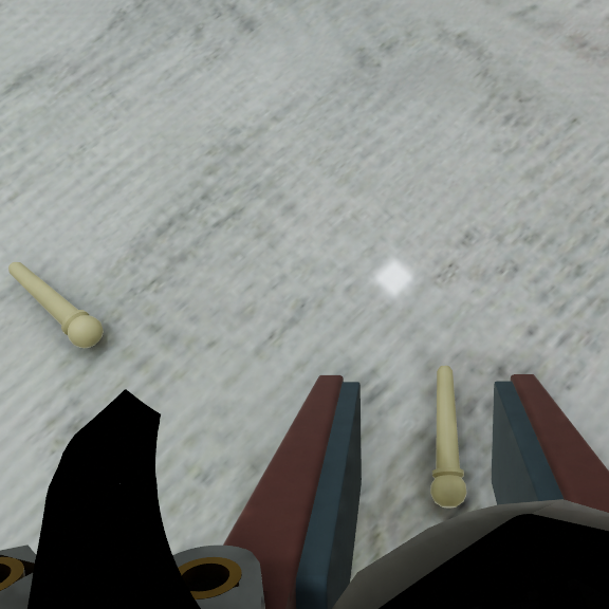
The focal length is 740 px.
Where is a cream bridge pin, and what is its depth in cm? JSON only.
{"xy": [454, 490], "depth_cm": 14.7}
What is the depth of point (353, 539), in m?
0.111
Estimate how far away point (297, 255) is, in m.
0.175
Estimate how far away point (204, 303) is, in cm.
17.1
